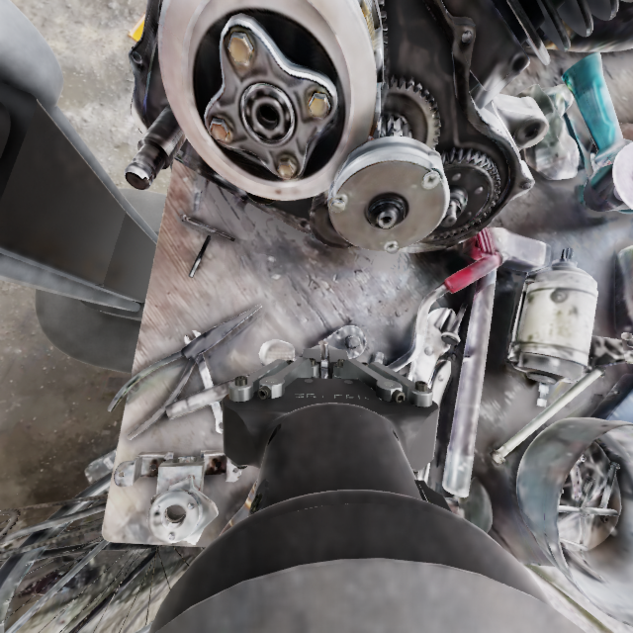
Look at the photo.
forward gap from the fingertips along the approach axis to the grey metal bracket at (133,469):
0.021 m
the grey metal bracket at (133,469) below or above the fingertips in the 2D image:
below
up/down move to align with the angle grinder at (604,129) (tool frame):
up by 0.231 m
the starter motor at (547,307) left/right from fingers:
right by 0.259 m
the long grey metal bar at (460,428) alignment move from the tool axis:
right by 0.160 m; down by 0.116 m
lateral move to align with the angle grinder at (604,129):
right by 0.347 m
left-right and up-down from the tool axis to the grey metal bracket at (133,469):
left by 0.186 m; down by 0.130 m
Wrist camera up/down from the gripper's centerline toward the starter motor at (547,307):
up
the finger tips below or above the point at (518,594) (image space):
above
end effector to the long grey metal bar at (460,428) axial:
0.066 m
